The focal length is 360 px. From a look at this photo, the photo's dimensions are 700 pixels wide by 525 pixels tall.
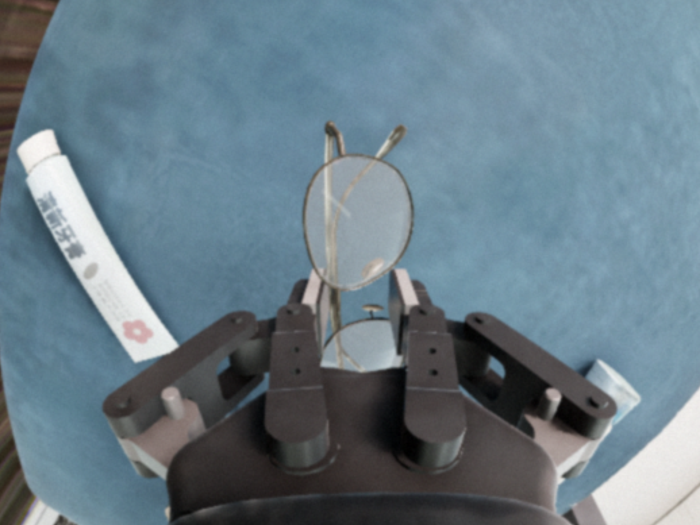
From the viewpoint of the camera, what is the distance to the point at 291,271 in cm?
21.9

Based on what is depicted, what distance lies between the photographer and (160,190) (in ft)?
0.656

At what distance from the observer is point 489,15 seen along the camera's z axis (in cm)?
16.2

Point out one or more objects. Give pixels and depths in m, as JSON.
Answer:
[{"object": "glasses", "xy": [354, 199], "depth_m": 0.132}, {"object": "white toothpaste tube", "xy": [120, 290], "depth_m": 0.210}]

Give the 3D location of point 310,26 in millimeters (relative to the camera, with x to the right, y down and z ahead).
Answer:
(-22, -130, 168)

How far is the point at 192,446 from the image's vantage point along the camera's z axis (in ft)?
0.208

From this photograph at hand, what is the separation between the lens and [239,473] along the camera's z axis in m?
0.058

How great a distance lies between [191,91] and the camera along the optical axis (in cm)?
17.9

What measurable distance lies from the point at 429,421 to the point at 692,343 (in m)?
0.384

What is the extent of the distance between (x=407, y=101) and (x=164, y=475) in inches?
7.73

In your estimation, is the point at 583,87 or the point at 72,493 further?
the point at 72,493

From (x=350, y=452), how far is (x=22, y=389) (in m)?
0.440

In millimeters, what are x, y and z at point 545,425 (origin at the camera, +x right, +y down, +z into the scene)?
(50, 41, 75)

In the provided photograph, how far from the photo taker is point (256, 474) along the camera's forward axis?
5.8 cm

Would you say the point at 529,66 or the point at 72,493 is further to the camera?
the point at 72,493

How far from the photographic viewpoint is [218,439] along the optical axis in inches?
2.59

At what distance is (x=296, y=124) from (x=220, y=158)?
4.8 cm

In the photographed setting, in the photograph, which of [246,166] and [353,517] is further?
[246,166]
